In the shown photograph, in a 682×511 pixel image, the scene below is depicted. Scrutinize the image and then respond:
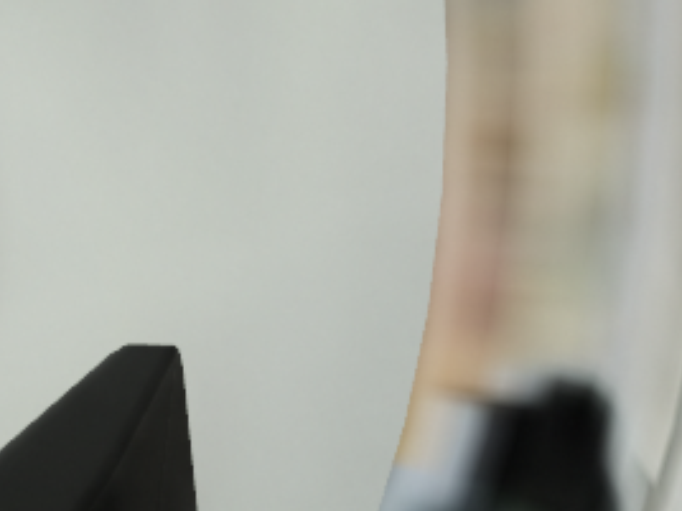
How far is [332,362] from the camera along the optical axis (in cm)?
15.6

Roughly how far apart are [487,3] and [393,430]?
0.035 meters

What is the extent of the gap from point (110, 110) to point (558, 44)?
0.093ft

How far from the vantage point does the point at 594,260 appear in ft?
0.486

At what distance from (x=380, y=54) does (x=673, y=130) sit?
18mm

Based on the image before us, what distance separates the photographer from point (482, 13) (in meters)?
0.138

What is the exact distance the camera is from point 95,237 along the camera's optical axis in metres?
0.151

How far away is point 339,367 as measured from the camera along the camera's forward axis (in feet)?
0.512

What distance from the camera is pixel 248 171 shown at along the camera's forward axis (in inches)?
5.77

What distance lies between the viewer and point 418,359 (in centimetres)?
15.5

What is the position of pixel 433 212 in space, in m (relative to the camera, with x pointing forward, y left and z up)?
(0.147, -0.006, 0.003)

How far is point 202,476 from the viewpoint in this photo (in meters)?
0.163

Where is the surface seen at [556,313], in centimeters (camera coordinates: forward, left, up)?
(15.1, -1.4, -0.4)

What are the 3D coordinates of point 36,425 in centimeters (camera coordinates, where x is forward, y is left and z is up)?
(10.3, 1.3, -0.7)

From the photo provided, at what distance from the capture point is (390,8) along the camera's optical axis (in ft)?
0.453

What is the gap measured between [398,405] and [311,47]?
0.029m
